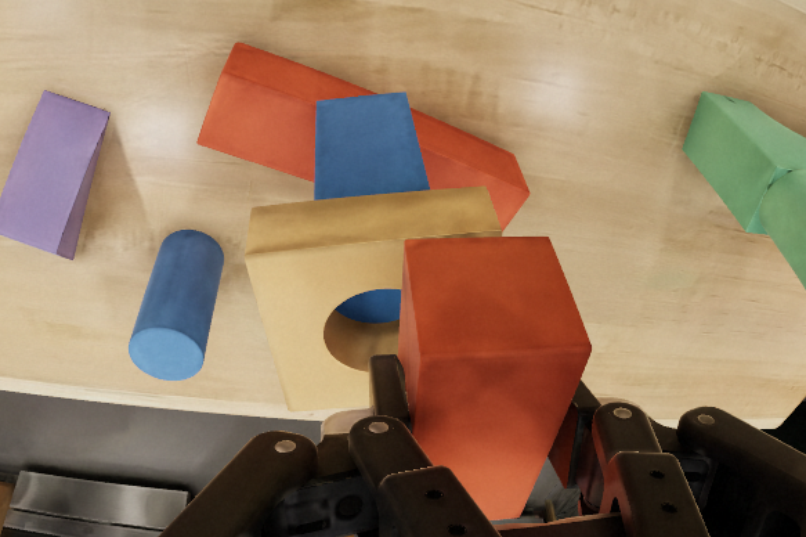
Operator: The large green arch block at (732,161), left or right of the fingertips, and how much?
1) right: 156 mm
2) left: 156 mm
Robot: 1
Operator: In the approach direction, what's the distance between the fingertips and the large green arch block at (732,161)?
1) 107 mm
2) 35 mm
3) 61 mm
4) 20 mm
Robot: 1
Operator: How far ahead, along the approach direction, is the purple triangular block at (72,141) from the gripper fingers?
1) 76 mm
2) 138 mm
3) 454 mm
4) 250 mm
Robot: 2
Operator: Where is the purple triangular block at (72,141) left-right relative to the gripper fingers, and how far?
1) left: 164 mm
2) right: 164 mm
Robot: 1
Operator: in gripper-cam coordinates, is the large green arch block at (732,161) an up move or a down move?
1) down
2) up
Robot: 2
